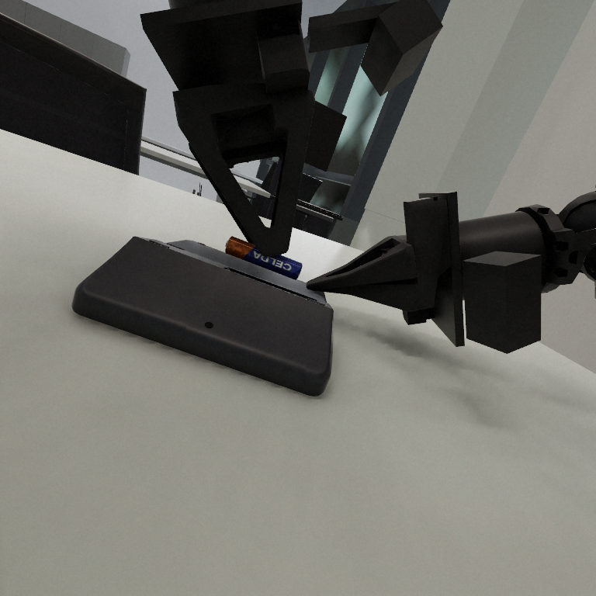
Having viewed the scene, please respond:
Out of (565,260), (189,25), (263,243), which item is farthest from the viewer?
(565,260)

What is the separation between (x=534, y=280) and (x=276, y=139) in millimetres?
143

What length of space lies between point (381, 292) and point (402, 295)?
1.4cm

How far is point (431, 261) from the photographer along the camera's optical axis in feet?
0.75

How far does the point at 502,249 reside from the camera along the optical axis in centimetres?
22.6

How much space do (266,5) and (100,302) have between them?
13.9cm

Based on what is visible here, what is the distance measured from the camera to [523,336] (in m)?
0.17

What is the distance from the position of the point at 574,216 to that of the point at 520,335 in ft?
0.50

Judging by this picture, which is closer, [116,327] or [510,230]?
[116,327]

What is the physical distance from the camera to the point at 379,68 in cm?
19.9

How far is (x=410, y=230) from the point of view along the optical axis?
0.742ft

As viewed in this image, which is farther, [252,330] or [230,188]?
[230,188]

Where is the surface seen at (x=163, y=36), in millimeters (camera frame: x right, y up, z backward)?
(-56, 109, -147)

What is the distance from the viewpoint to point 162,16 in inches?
5.57

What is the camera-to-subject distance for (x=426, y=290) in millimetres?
233

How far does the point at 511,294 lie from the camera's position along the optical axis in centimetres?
15.8

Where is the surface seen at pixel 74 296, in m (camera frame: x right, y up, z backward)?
(-0.094, 0.001, -0.149)
